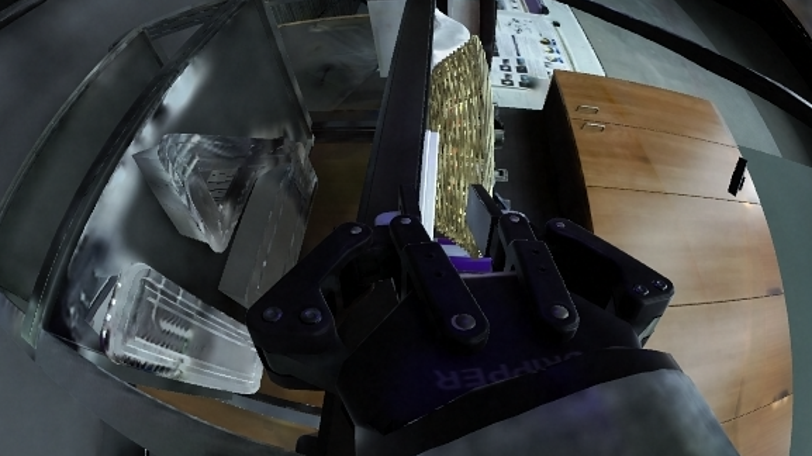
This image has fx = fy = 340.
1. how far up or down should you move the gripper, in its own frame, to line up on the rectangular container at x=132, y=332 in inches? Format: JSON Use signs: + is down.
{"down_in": 4.9}
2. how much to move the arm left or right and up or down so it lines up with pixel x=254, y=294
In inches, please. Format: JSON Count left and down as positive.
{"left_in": 9.1, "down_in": 10.4}
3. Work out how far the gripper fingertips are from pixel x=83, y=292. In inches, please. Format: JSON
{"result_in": 14.4}
